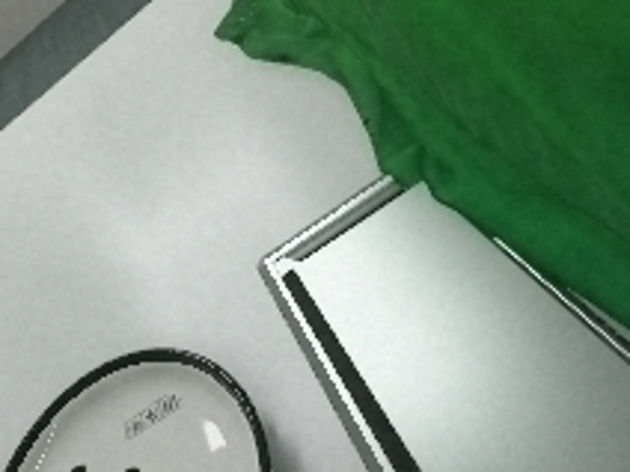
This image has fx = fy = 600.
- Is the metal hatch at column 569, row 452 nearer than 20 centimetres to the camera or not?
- nope
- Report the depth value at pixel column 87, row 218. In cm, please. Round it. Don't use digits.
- fifty-one centimetres
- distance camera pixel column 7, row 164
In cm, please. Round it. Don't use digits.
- sixty-nine centimetres
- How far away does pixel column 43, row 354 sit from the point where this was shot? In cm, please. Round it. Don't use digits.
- forty-two centimetres
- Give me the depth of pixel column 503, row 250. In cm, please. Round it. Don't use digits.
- thirty-two centimetres
